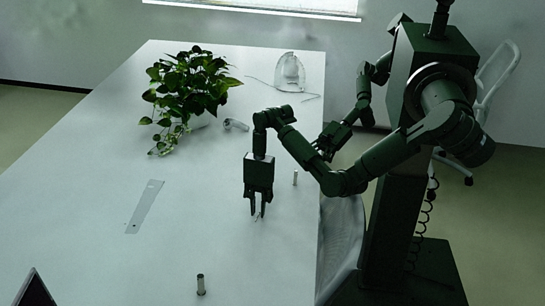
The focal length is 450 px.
In this photo, of the flat grey strip at (135, 225) and the green plant at (186, 113), the more distant one is the green plant.
The picture puts the silver metal pin at (200, 276) at a depth of 1.21 m.
The picture puts the spot at pixel (89, 236) at a depth of 1.41 m.
The distance from the camera to the spot at pixel (128, 112) minus the distance to the spot at pixel (19, 216) comes out to 0.65 m.
The distance between the lens and the spot at pixel (430, 81) is 1.21 m.
From where the picture was taken, the spot at pixel (275, 205) is about 1.58 m away.
